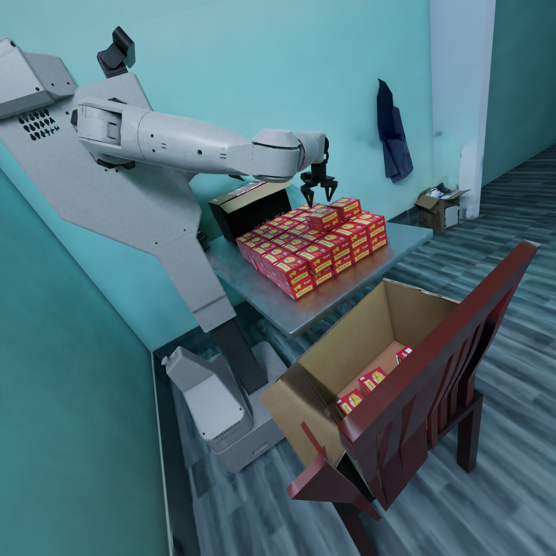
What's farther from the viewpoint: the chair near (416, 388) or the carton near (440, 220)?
carton
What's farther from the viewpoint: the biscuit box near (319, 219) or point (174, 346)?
point (174, 346)
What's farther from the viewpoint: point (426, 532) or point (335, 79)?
point (335, 79)
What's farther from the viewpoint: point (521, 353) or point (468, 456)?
point (521, 353)
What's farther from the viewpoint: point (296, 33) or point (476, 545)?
point (296, 33)
